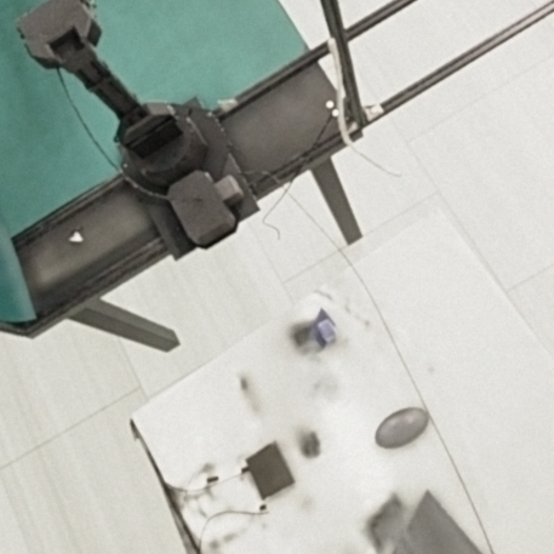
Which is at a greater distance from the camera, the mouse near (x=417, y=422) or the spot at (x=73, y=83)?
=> the spot at (x=73, y=83)
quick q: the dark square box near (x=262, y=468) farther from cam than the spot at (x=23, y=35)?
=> yes
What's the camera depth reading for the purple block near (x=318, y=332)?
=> 1.3 m
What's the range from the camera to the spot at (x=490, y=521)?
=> 1.2 m
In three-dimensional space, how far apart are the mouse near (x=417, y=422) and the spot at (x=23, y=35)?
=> 0.8 m
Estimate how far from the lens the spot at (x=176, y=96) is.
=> 1.4 m
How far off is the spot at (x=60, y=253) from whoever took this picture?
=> 1.4 m
